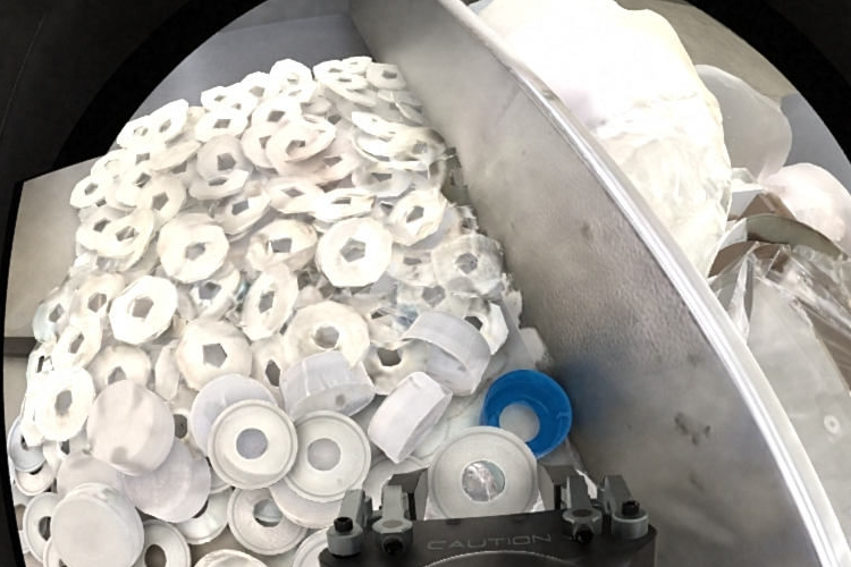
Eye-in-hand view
According to the wrist camera, the blue cap at 549,392 sits relative to the claw's center line at 28mm up.
The sideways correction needed to align the end effector with the blue cap at 549,392 is 49mm to the right.
The approach-axis offset between the TCP and the blue cap at 549,392 is 91mm.
